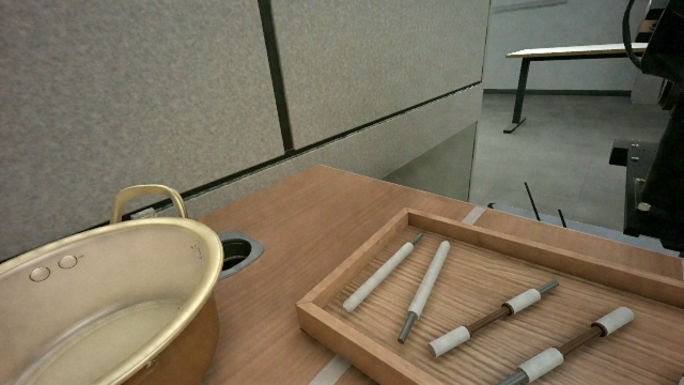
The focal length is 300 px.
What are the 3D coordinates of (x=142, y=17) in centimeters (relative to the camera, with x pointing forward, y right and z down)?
(29.5, -19.8, -17.3)

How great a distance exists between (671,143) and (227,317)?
16.60 inches

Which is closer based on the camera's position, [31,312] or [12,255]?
[31,312]

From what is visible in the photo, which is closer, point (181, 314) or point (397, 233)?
point (181, 314)

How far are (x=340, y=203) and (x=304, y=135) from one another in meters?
0.162

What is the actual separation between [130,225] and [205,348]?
0.121 m

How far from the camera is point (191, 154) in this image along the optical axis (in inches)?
14.22

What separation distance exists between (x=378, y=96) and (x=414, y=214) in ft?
1.261

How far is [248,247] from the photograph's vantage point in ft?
1.053

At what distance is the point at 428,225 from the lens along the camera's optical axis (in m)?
0.291

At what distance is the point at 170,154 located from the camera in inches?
13.52

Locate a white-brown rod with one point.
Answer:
(539,365)

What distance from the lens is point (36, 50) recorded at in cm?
24.8

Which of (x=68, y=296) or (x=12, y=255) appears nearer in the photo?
(x=68, y=296)

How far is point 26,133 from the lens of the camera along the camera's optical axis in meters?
0.255

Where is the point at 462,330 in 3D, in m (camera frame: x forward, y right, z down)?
(0.182, 0.073, 0.084)

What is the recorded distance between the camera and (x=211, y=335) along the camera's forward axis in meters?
0.188

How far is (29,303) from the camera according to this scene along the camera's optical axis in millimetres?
205
